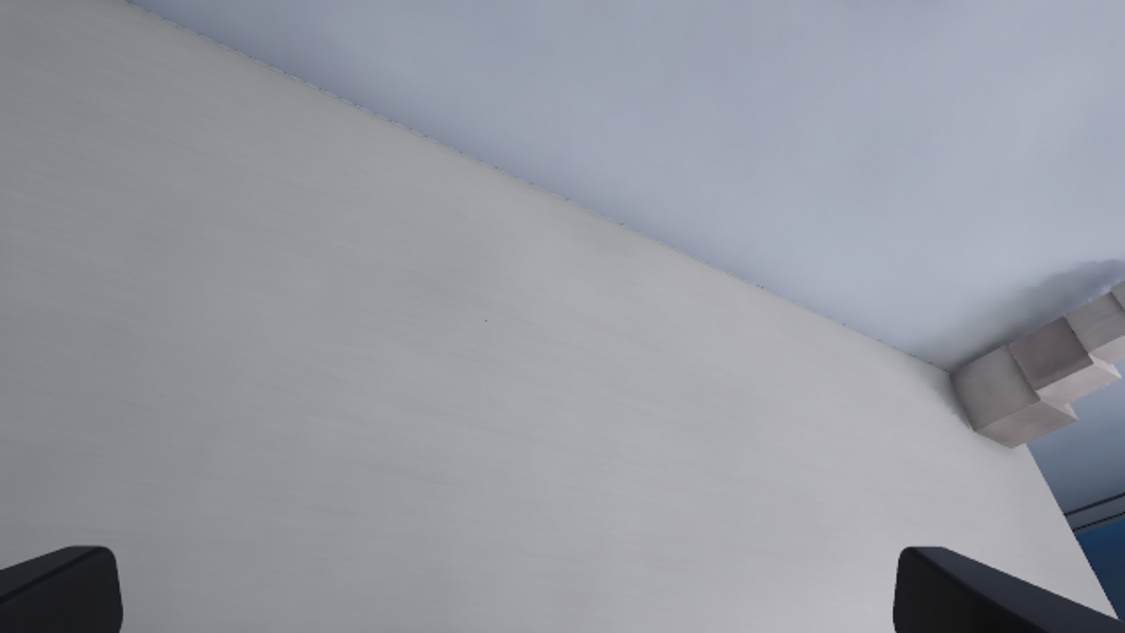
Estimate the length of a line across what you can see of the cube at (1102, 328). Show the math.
Real size ≈ 6.8 cm
Endpoints: (1088, 302), (1119, 360)
Apparent size = √((1119 − 1088)² + (360 − 302)²) = 66 px
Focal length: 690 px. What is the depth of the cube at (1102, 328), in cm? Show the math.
Depth = focal length × real size ÷ apparent size = 690 × 6.8 ÷ 66 = 71.1 cm
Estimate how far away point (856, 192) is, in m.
0.60
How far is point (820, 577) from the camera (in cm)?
50.0
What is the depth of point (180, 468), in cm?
30.2
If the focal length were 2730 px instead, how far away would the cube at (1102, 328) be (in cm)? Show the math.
Depth = focal length × real size ÷ apparent size = 2730 × 6.8 ÷ 66 = 281.3 cm
